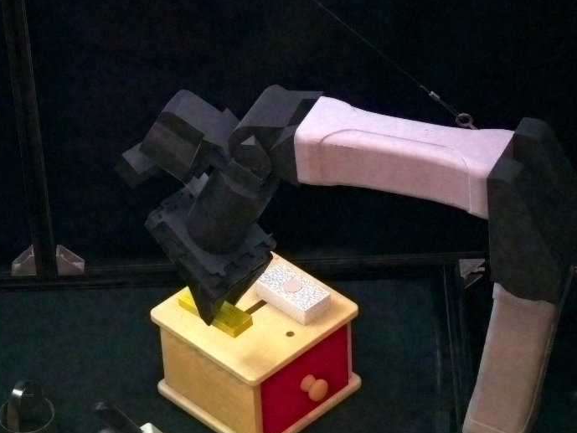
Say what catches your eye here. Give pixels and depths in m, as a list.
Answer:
- white rectangular block (288, 286): 2.366 m
- yellow block (234, 326): 2.231 m
- dark open cylinder (36, 409): 2.413 m

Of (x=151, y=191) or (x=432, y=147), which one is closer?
(x=432, y=147)

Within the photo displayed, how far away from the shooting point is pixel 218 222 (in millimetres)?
2131

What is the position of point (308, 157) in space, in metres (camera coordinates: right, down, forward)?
(0.017, -0.050, 2.024)

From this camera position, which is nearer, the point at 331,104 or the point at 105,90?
the point at 331,104

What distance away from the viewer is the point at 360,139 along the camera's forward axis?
2.006 meters

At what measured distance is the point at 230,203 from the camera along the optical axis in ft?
6.898

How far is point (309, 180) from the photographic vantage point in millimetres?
2040

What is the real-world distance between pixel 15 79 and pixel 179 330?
0.303 meters

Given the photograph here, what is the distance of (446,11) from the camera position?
2384 mm

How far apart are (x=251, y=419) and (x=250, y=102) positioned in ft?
1.096

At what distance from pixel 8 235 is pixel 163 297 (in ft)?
0.585

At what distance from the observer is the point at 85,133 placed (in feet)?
8.110

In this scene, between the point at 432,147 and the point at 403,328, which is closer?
the point at 432,147

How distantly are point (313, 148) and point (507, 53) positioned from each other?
46.0 centimetres

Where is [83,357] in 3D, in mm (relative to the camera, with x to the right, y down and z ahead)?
(-214, 147, 2493)

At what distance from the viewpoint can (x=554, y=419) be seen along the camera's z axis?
2.397m

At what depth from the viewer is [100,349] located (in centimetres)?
250.1
